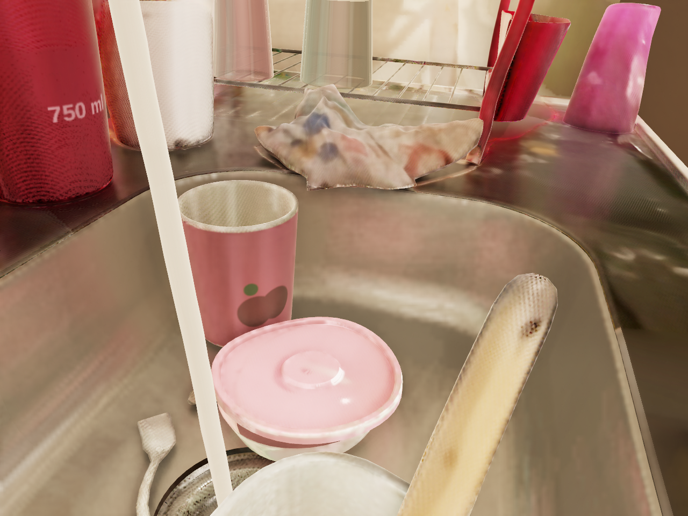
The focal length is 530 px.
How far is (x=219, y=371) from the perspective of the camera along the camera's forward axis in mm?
326

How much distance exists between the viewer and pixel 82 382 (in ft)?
1.087

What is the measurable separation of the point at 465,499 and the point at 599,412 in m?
0.121

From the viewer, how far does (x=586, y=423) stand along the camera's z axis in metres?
0.256

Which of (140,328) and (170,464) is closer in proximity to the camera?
(170,464)

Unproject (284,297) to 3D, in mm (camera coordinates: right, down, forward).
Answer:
(-42, 28, 380)

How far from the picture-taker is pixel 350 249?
43.9 cm

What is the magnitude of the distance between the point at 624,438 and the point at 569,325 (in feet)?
0.409

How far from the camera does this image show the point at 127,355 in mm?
364

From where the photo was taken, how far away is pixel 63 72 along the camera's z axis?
0.318 meters

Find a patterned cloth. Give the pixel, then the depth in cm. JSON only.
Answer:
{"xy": [327, 118], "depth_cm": 42.2}

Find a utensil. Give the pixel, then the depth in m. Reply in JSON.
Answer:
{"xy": [149, 429], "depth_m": 0.315}

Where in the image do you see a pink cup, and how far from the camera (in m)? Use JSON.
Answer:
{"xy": [605, 98], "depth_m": 0.569}

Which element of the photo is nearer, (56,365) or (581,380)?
(581,380)

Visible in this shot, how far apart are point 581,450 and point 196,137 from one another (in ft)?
1.242

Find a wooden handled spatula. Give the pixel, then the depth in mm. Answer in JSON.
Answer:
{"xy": [457, 487], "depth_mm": 155}

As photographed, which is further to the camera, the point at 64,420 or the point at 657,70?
the point at 657,70

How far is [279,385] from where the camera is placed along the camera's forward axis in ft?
1.044

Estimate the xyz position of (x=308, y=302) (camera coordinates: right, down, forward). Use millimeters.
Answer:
(-29, 37, 442)

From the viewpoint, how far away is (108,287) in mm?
353

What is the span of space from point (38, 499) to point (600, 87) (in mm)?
603
